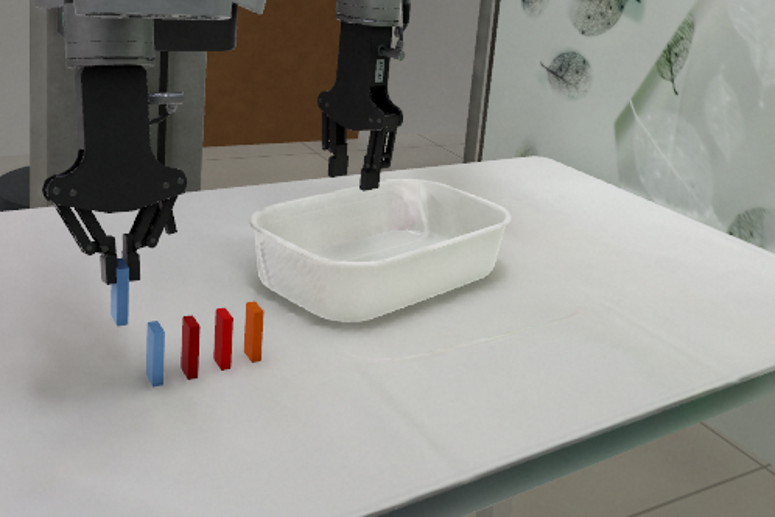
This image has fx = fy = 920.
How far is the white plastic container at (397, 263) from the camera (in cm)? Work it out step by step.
Actual size ≈ 24.3 cm
Edge pixels: (258, 275), (510, 220)
Size in pixels = sqrt((510 - 258)^2 + (275 - 220)^2) = 258 px
Distance from the camera = focal length * actual size / size in pixels = 920 * 24.3 / 258 = 86.7 cm
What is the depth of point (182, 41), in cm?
104.6
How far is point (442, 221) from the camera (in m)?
0.990
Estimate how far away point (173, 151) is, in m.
1.213
